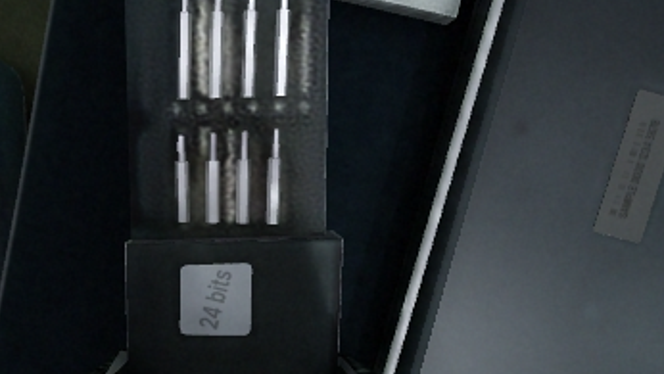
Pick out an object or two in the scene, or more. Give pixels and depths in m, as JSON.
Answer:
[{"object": "dark grey screwdriver case", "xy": [261, 39], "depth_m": 0.129}]

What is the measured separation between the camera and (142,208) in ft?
0.413

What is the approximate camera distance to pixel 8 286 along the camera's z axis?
0.181m

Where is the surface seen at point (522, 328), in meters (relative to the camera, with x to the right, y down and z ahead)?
(0.064, 0.050, 0.191)

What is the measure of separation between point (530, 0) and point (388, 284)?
0.107 meters

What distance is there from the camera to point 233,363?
0.419ft

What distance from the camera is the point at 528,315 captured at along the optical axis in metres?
0.192

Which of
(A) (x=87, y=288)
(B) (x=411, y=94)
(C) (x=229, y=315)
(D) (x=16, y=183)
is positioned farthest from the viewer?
(D) (x=16, y=183)

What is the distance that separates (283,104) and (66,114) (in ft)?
0.335

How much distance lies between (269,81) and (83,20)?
3.94 inches

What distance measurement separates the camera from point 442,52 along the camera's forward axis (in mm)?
212

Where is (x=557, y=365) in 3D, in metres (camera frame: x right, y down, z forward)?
(0.077, 0.063, 0.194)

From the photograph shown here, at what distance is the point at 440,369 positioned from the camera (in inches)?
7.32

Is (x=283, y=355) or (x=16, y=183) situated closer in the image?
(x=283, y=355)

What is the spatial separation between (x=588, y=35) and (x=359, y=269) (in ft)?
0.353

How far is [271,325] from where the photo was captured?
129 millimetres

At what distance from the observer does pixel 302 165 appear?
13.3 centimetres
